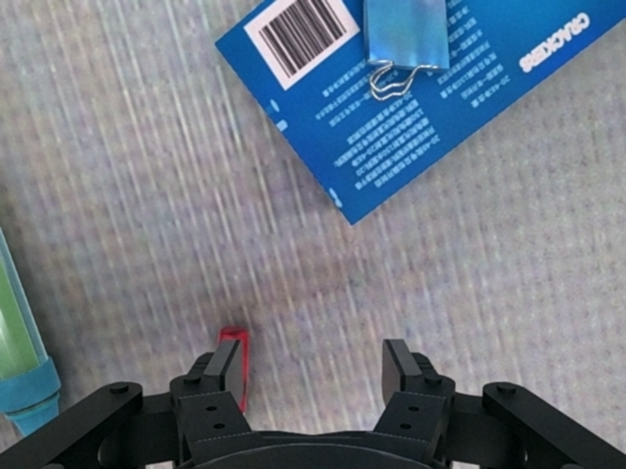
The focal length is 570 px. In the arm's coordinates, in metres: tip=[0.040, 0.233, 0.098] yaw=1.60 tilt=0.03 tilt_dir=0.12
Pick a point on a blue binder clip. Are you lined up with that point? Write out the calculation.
Blue binder clip: at (422, 44)
Where the gripper would land: (312, 288)
Error right in the image ≈ 0.043 m
Error up in the image ≈ 0.117 m
Image right, in the arm's axes = (cos(yaw), sin(yaw)) = (cos(1.60), sin(1.60)) = (-0.029, 1.000)
Image up, in the arm's axes = (-sin(yaw), cos(yaw)) = (-1.000, -0.029)
Move = error right · image right + error up · image up = 0.043 · (-0.029, 1.000) + 0.117 · (-1.000, -0.029) = (-0.118, 0.040) m
New position = tip + move = (0.040, 0.233) + (-0.118, 0.040) = (-0.078, 0.273) m
Distance to move = √((-0.118)² + 0.040²) = 0.125 m
Lined up (within 0.02 m)? 0.125 ≥ 0.02, so no
